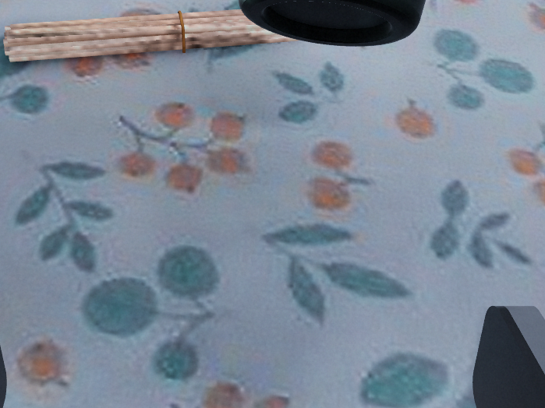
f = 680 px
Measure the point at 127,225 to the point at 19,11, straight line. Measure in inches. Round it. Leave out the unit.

7

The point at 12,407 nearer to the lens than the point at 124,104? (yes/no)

Yes

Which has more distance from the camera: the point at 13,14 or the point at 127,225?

point at 13,14

